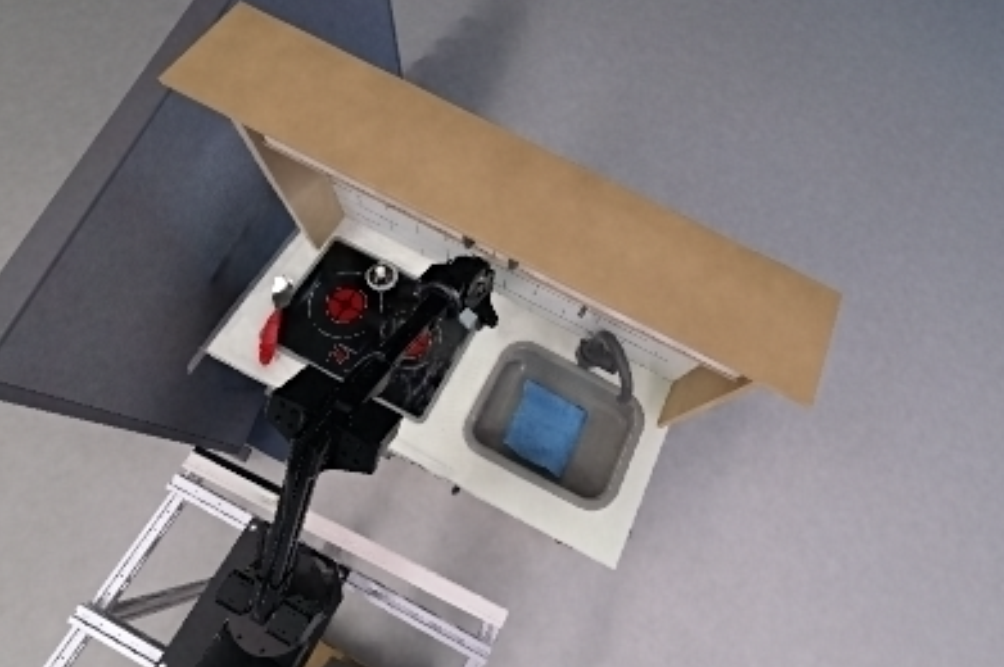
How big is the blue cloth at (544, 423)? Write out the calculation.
Real size ≈ 11.0 cm
Edges: (527, 458), (559, 395)
Apparent size = sqrt((559 - 527)^2 + (458 - 395)^2) = 71 px
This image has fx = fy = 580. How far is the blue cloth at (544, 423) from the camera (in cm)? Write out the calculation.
Distance from the camera = focal length * real size / apparent size = 580 * 11.0 / 71 = 89.9 cm
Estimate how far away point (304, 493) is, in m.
0.50
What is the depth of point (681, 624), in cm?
125.5
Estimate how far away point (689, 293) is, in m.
0.51
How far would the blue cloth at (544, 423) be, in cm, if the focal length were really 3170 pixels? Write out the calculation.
Distance from the camera = focal length * real size / apparent size = 3170 * 11.0 / 71 = 491.1 cm
